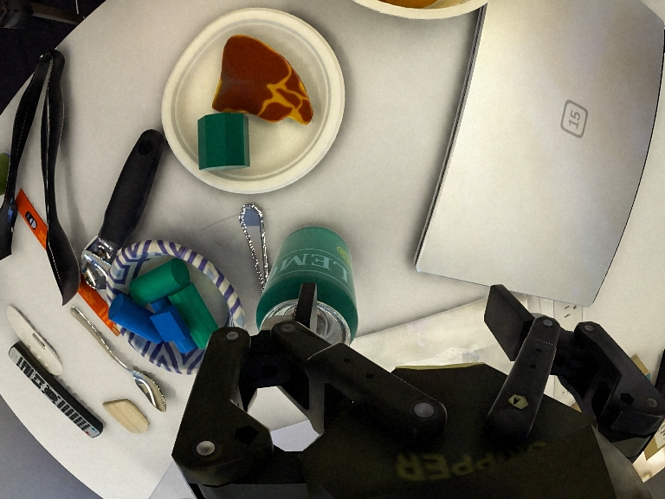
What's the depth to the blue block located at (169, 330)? 0.282 m.
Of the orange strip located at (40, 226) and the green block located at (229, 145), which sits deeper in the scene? The orange strip.
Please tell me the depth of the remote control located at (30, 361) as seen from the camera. 0.361 m.
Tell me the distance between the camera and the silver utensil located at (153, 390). 0.373 m.
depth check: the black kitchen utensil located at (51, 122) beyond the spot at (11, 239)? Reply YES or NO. NO.
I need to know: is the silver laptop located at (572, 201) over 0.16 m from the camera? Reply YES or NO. YES.
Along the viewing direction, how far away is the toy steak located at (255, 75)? 0.233 m.
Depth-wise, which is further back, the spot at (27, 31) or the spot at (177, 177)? The spot at (27, 31).
